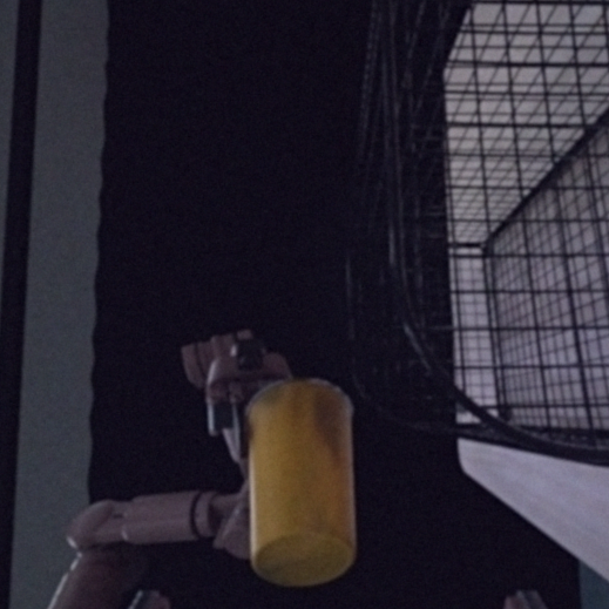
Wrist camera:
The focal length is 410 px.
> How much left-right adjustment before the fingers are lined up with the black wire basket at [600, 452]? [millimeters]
79 mm to the right
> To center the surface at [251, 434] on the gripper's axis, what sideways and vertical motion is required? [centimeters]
6.0 cm to the left; 6.1 cm down
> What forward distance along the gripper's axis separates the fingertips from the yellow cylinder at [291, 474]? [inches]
4.8 in
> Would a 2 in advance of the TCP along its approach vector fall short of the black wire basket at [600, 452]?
no
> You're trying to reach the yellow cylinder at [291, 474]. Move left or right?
left
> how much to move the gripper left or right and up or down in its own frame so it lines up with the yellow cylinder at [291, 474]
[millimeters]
26 mm to the left; 56 mm down
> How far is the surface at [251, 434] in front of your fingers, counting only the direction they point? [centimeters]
17.3 cm
